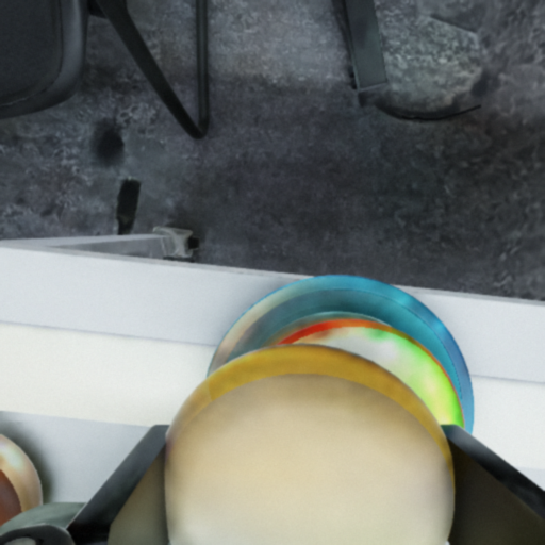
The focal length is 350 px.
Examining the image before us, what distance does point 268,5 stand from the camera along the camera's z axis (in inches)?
33.22

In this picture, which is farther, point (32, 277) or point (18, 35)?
point (18, 35)

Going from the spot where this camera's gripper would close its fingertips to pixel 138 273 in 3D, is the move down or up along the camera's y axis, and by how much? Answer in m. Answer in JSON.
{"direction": "up", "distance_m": 0.046}

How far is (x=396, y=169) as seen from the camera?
2.941 feet

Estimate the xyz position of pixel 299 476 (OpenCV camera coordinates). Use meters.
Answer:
(0.005, 0.040, 0.069)

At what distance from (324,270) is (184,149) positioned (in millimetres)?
469

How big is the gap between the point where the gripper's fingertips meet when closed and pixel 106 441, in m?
0.095

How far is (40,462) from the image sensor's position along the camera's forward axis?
0.475ft

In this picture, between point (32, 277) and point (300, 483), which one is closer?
point (300, 483)

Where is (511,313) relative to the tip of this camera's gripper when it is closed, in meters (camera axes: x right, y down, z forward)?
(0.086, -0.030, 0.050)

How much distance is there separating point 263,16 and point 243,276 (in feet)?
3.083

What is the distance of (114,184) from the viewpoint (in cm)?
89.7

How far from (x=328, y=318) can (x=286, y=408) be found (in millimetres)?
51

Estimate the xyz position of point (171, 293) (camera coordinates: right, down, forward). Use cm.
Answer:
(-3.9, 0.8, 13.6)

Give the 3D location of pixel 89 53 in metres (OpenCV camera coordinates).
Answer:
(-0.441, -0.528, 0.855)

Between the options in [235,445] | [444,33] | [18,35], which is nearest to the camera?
[235,445]

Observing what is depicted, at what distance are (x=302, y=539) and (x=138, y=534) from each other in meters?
0.033

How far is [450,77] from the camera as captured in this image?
2.847 feet

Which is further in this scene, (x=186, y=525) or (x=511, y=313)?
(x=511, y=313)

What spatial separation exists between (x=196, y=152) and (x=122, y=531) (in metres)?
0.917

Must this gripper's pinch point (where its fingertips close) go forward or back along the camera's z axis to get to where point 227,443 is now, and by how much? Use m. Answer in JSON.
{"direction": "back", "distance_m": 0.020}

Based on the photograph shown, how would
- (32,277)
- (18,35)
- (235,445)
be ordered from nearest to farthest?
1. (235,445)
2. (32,277)
3. (18,35)

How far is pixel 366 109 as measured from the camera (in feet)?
2.875

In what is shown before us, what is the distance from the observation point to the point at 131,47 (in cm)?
47.1

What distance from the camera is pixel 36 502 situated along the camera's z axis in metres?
0.137

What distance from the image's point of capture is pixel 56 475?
145 millimetres

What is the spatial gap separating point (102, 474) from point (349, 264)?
0.835 meters
